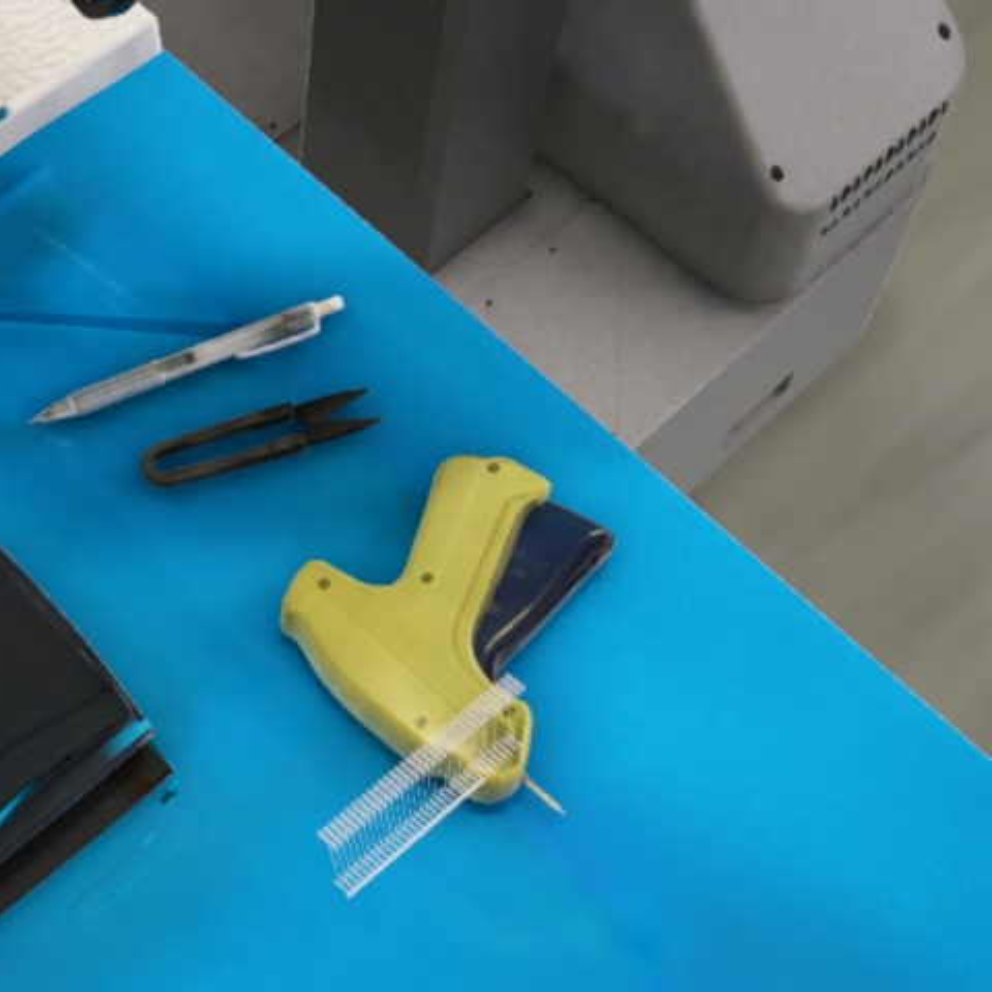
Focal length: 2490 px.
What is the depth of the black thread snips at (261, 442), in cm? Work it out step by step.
True size ~ 2.2 cm
Opposite edges: (253, 413), (267, 462)
Apparent size = sqrt((267 - 253)**2 + (462 - 413)**2) = 51 px
Distance = focal length * true size / apparent size = 2490 * 2.2 / 51 = 107.4 cm
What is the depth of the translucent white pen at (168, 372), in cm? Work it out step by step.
True size ~ 14.3 cm
Opposite edges: (37, 423), (342, 306)
Apparent size = sqrt((342 - 37)**2 + (423 - 306)**2) = 327 px
Distance = focal length * true size / apparent size = 2490 * 14.3 / 327 = 108.9 cm
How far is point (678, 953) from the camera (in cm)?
93.9
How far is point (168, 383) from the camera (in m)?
1.05
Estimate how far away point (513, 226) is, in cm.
173.4
